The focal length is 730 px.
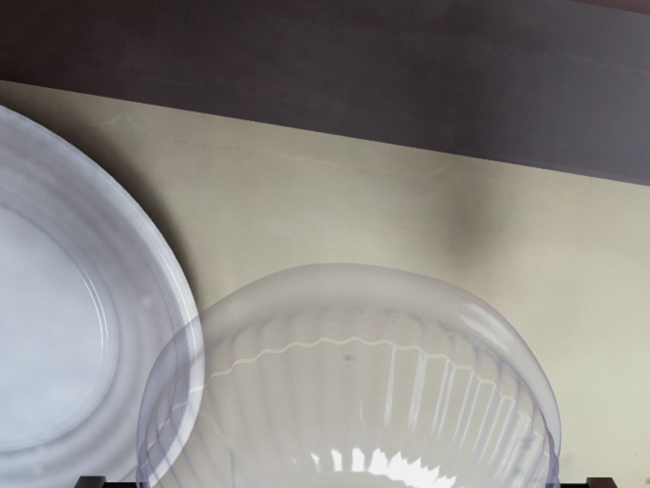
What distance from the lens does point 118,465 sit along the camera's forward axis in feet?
0.637

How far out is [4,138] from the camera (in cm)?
15.5

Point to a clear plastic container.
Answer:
(471, 471)

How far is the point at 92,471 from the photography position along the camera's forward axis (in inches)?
7.78

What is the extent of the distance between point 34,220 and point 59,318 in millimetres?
26

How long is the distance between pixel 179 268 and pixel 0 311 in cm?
5.2

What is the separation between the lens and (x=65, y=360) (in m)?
0.189

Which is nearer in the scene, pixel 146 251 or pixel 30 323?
pixel 146 251

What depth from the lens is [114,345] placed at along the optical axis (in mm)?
188

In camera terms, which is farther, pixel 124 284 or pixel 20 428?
pixel 20 428

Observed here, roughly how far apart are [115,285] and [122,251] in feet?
0.042

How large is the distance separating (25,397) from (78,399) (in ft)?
0.046

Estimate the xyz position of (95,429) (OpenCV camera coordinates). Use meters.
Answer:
(-0.062, 0.050, 0.197)

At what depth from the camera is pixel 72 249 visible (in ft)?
0.579

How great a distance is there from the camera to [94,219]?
166mm

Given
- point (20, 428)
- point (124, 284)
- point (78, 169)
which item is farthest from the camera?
point (20, 428)

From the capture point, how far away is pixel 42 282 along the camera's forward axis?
0.180m

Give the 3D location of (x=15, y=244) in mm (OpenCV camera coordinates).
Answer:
(-74, 0, 176)
